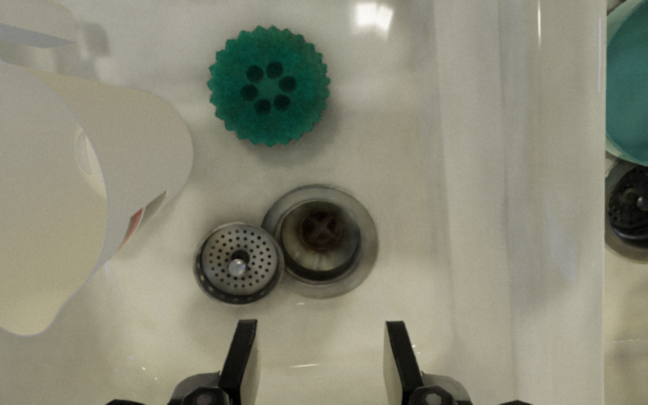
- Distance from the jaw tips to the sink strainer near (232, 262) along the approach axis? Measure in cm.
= 24.8
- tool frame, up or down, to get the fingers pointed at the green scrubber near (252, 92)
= up
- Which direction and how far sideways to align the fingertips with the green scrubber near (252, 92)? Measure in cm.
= left: 5.8
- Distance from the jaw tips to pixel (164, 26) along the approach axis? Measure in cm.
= 29.4
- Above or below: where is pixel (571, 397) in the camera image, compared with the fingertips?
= below
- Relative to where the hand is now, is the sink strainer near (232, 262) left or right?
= left
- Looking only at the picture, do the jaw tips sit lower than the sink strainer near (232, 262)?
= yes
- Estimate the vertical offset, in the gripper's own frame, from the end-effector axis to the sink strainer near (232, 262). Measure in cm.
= down: 8.2
